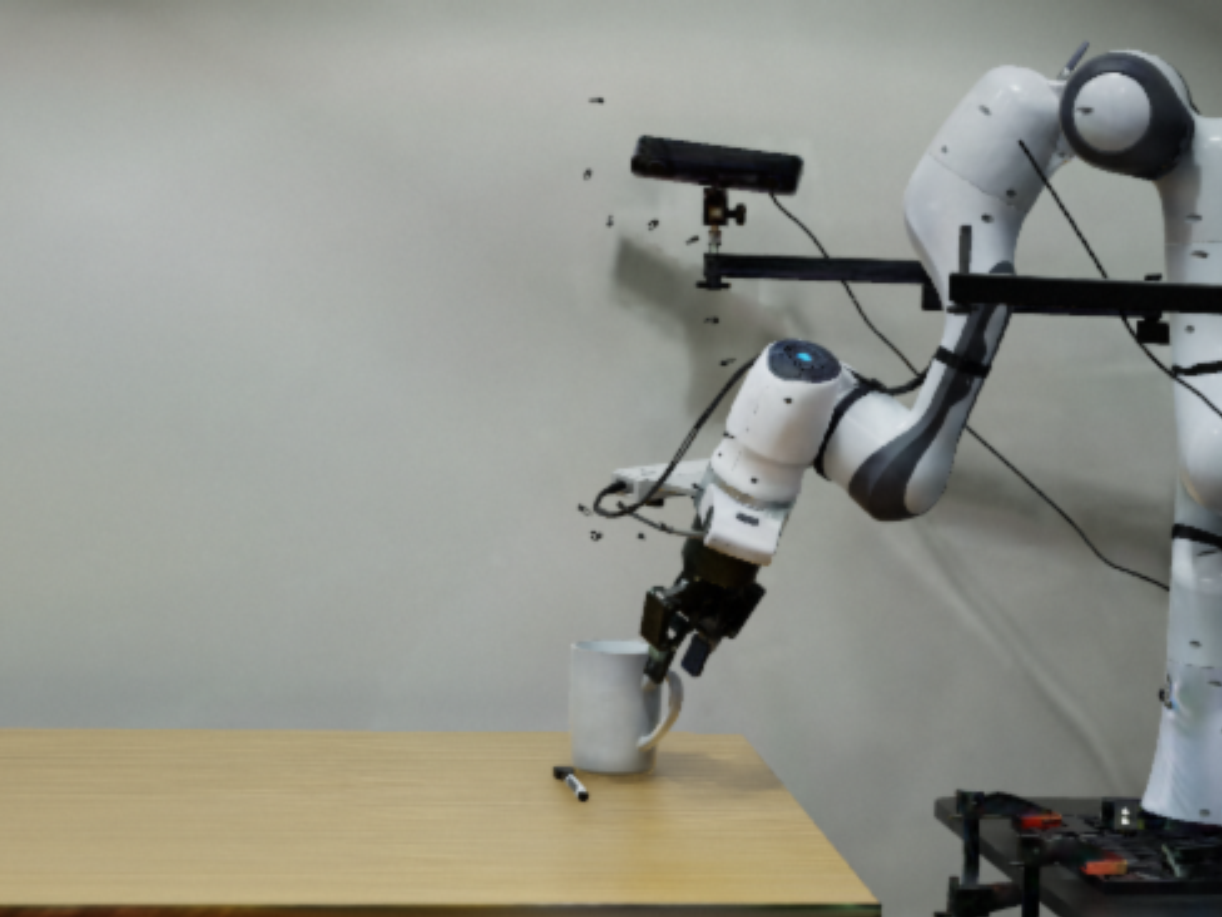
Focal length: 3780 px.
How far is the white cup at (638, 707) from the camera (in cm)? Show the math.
Physical size ≈ 11.0 cm
Edges: (571, 707), (681, 707)
Size in the image = 681 - 571 = 110 px
Distance from the camera = focal length * physical size / size in the image = 3780 * 11.0 / 110 = 378.0 cm
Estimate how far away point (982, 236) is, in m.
3.424
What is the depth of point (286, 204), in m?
3.861
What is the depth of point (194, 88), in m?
3.830
